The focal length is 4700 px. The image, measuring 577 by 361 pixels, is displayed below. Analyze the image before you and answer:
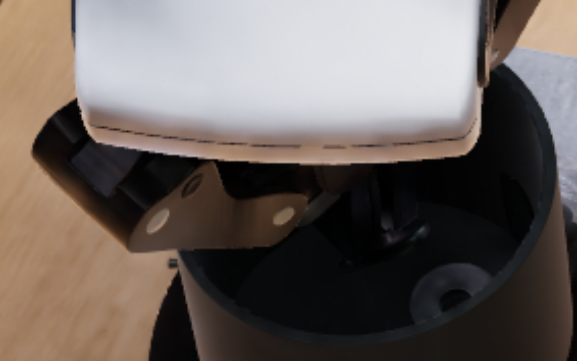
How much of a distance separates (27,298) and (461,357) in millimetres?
126

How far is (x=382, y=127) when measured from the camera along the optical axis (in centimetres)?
73.5

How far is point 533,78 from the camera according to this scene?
103.3cm

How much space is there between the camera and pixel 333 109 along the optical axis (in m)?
0.734

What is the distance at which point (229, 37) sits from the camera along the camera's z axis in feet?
2.413

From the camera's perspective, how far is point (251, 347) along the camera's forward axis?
0.935m

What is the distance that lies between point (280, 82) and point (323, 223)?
0.697 feet

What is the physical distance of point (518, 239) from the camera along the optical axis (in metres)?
1.003

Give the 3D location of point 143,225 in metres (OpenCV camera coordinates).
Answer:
(-0.026, 0.008, 0.852)

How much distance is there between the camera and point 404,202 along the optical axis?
3.079 ft

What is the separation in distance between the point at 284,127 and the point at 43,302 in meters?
0.289

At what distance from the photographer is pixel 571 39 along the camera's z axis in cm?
103.8

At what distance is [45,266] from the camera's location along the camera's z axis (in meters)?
1.024

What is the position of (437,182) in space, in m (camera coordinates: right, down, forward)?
(0.032, 0.000, 1.006)

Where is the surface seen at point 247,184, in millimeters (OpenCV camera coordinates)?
(-8, 1, 885)
